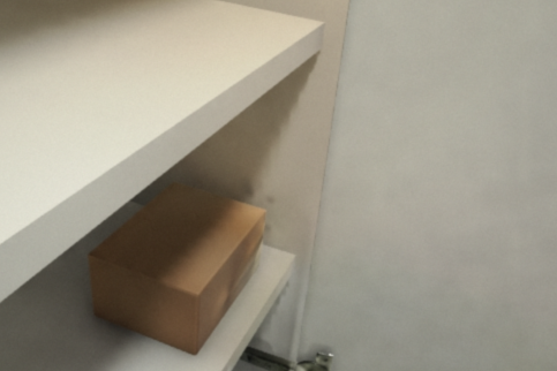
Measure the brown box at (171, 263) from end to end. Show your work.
True span ~ 12.8 cm
Edges: (143, 335), (201, 190)
Span in the image = sqrt((201 - 143)**2 + (335 - 190)**2) = 156 px
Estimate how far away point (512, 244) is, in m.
0.458
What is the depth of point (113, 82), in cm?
25.1
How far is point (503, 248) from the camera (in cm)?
46.1
